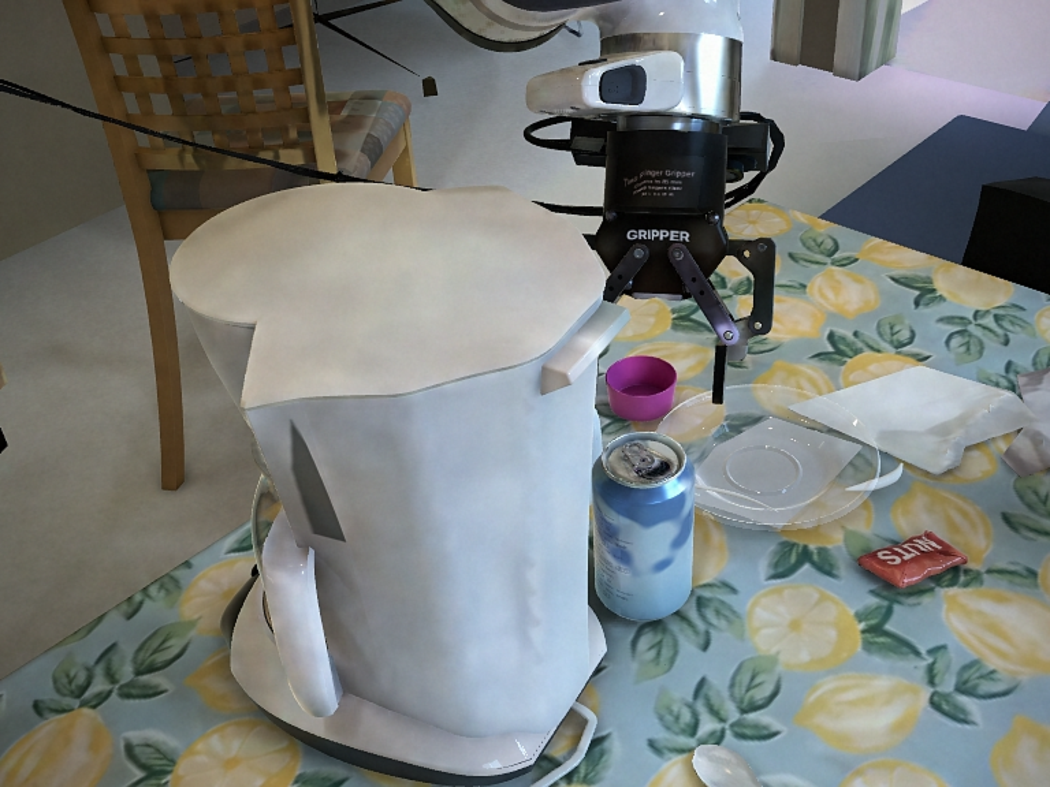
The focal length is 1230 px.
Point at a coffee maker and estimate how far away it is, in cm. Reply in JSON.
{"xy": [283, 564], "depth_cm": 63.9}
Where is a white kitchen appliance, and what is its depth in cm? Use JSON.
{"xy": [438, 444], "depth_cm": 57.7}
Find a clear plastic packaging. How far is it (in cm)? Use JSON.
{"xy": [749, 442], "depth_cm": 97.4}
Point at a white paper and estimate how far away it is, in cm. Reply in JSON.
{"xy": [908, 413], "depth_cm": 99.2}
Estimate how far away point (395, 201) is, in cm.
67.3
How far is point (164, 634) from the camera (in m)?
0.849
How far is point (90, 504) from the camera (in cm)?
213.1
